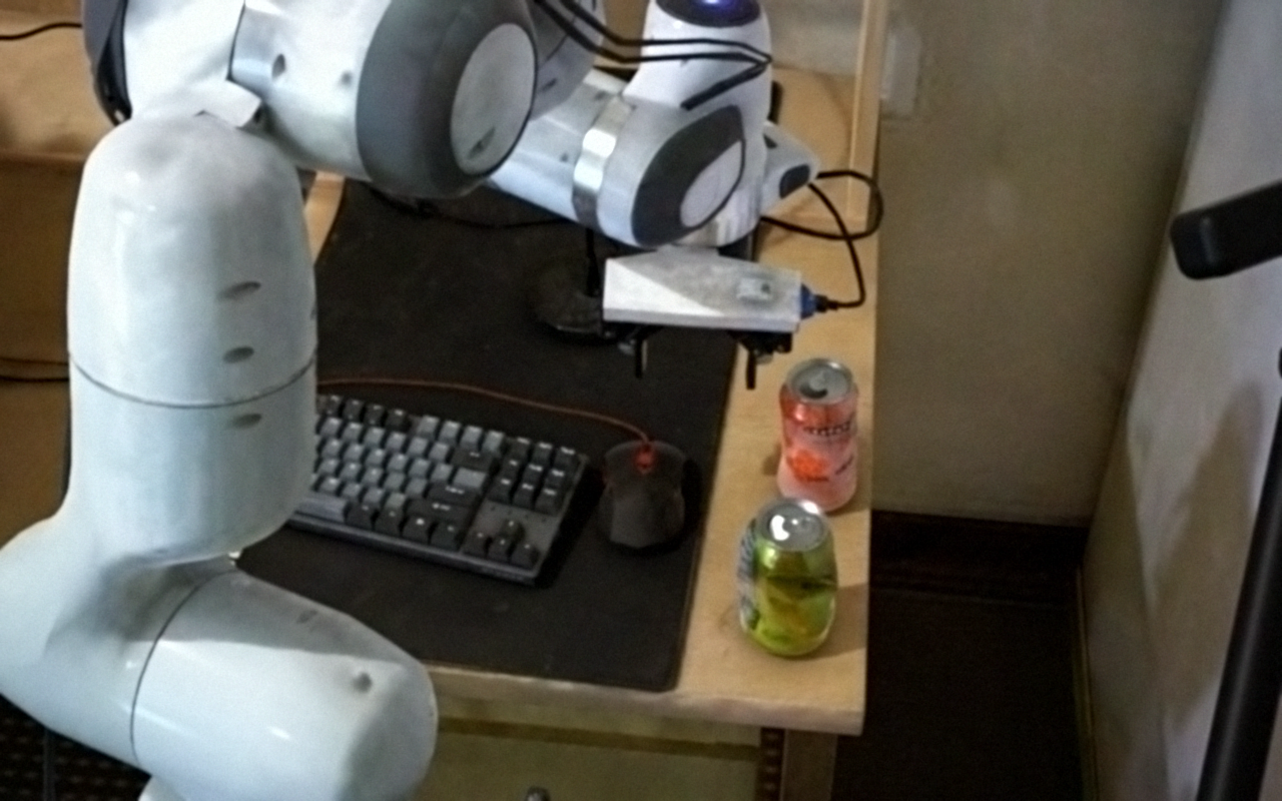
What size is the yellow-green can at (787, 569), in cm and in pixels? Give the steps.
Real span ≈ 12.4 cm
Edges: (787, 496), (787, 654)
Apparent span = 654 - 496 = 158 px
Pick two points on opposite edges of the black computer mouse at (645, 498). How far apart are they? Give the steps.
Real span ≈ 6.6 cm
Edges: (602, 496), (684, 500)
Apparent span = √((684 - 602)² + (500 - 496)²) = 82 px
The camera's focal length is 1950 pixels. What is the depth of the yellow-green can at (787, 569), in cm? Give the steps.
Distance from the camera = focal length · real span / apparent span = 1950 · 12.4 / 158 = 153.0 cm
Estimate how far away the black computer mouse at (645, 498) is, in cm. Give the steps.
Distance from the camera = focal length · real span / apparent span = 1950 · 6.6 / 82 = 157.0 cm
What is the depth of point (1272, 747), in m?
1.56
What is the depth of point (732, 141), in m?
1.24
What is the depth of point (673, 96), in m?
1.22
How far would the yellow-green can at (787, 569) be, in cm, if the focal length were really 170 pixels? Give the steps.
Distance from the camera = focal length · real span / apparent span = 170 · 12.4 / 158 = 13.3 cm
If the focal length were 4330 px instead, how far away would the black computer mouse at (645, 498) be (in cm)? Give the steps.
Distance from the camera = focal length · real span / apparent span = 4330 · 6.6 / 82 = 348.5 cm
